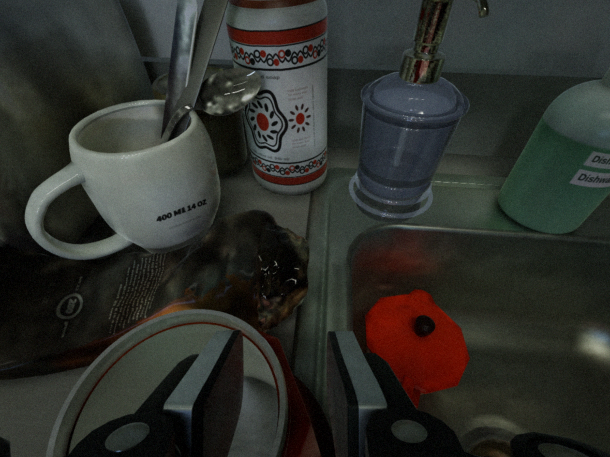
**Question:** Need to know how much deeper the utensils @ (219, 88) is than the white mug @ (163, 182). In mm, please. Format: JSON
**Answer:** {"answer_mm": 37}

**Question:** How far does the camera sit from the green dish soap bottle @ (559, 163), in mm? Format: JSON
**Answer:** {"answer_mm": 273}

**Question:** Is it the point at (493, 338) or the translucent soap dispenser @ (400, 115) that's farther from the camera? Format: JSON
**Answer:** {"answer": "point at (493, 338)"}

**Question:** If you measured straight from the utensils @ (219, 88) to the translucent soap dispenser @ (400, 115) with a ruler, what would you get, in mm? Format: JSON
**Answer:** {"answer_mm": 144}

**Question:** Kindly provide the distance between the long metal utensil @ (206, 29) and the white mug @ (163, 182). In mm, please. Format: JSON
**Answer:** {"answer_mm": 116}

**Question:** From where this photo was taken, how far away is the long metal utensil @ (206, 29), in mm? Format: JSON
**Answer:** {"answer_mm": 225}

